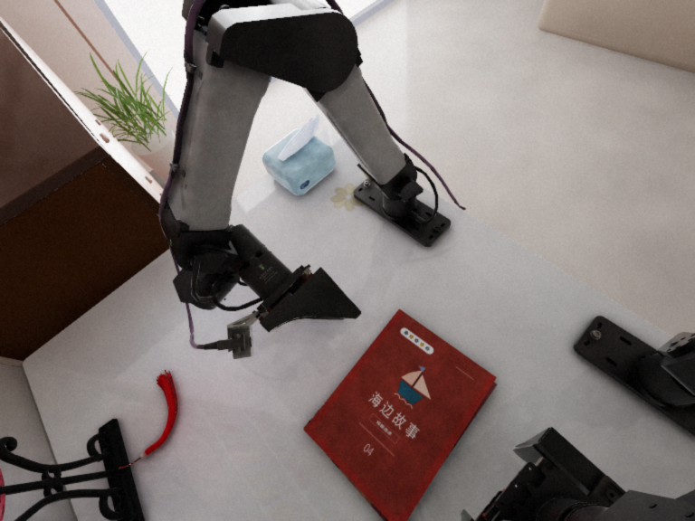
Could you work out the distance between the red storybook at <406, 385> and the spot at <649, 198> (centimeters)?
161 cm

Could you work out the distance between the red tassel at <171, 403> and the spot at <215, 219> (centimeters)?
34 cm

Could you work out the distance between the spot at <387, 518> and the spot at <463, 182> (centimeters)?
147 cm

